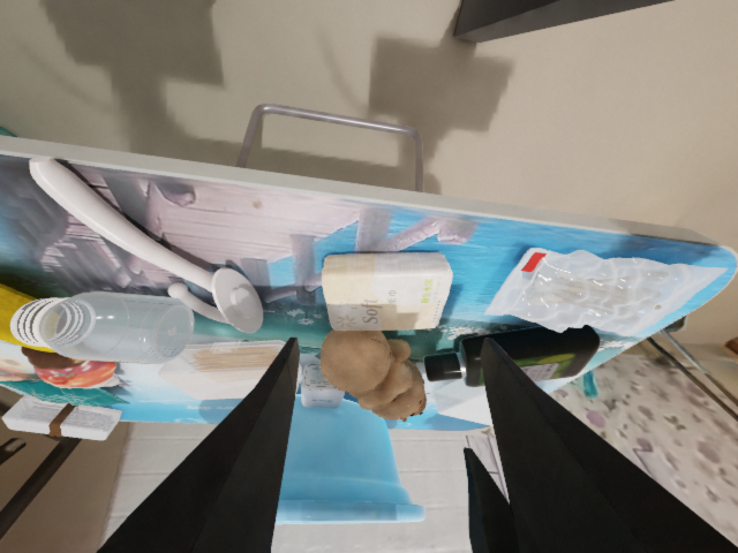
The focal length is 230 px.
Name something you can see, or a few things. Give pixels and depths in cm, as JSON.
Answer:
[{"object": "soft tissue pack", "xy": [421, 288], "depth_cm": 11.5}, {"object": "tan bear", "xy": [403, 391], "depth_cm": 15.5}, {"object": "clear plastic bottle", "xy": [88, 322], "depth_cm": 11.8}, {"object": "white hook", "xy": [248, 311], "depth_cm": 13.4}]

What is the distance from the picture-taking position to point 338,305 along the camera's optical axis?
12.4cm

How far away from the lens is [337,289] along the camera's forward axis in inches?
4.56

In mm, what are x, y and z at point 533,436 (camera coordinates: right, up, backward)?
(55, -53, -76)

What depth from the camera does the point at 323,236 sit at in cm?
11.8

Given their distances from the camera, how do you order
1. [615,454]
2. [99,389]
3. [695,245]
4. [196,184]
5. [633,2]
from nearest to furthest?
1. [615,454]
2. [196,184]
3. [695,245]
4. [633,2]
5. [99,389]

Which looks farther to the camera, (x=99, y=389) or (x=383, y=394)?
(x=99, y=389)

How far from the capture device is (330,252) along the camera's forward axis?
0.412 feet

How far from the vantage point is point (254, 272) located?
0.135 meters

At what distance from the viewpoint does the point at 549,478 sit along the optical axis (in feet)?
0.229

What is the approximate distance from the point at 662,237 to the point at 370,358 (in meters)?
0.171

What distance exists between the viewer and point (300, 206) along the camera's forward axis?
10.7 cm

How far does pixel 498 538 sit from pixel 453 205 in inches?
12.12

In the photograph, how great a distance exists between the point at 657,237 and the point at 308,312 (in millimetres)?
205

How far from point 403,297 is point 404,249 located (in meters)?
0.026

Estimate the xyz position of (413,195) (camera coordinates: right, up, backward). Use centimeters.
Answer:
(2.2, 4.1, -11.4)

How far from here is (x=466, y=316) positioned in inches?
6.50
